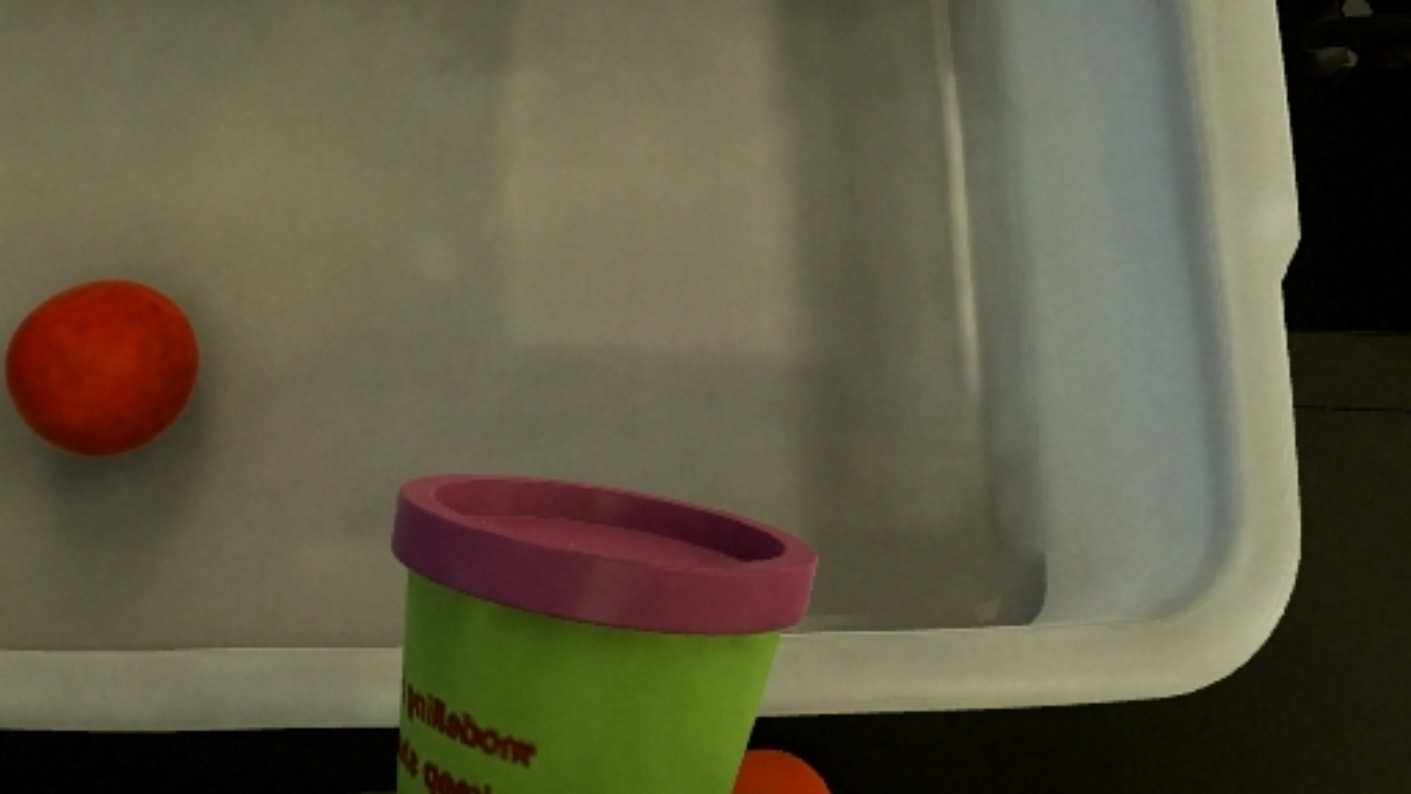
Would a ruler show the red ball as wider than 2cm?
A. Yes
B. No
A
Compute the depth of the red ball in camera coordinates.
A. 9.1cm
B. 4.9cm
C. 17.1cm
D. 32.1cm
D
